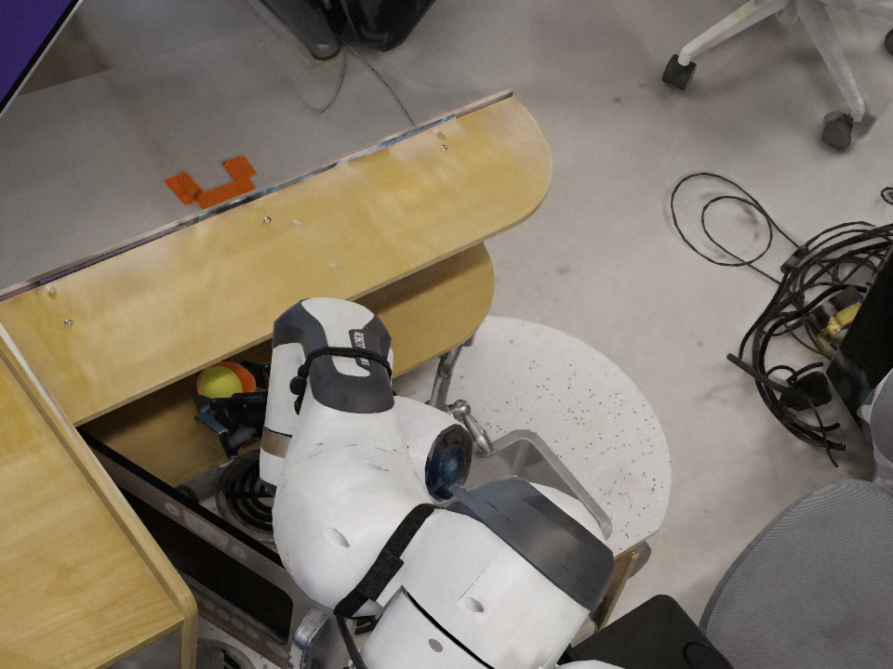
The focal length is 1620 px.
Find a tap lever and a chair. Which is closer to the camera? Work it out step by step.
Tap lever: at (460, 412), depth ≈ 197.3 cm
Chair: at (835, 137), depth ≈ 330.9 cm
Compare the depths: 197.3 < 330.9
Closer to the camera: tap lever
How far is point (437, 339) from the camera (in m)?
1.783
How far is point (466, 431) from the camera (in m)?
1.413
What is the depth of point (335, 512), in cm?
103.5
